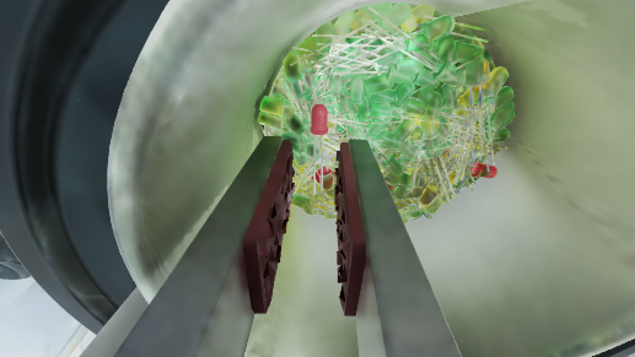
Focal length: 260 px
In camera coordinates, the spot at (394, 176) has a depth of 0.096 meters.
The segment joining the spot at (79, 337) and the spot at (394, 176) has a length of 0.477 meters.
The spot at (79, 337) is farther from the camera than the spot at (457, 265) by 0.264 meters.
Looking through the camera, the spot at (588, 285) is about 0.062 meters away.
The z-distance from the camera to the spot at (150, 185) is 0.040 meters.
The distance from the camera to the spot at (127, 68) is 0.114 meters.
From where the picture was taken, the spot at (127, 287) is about 0.202 meters away.
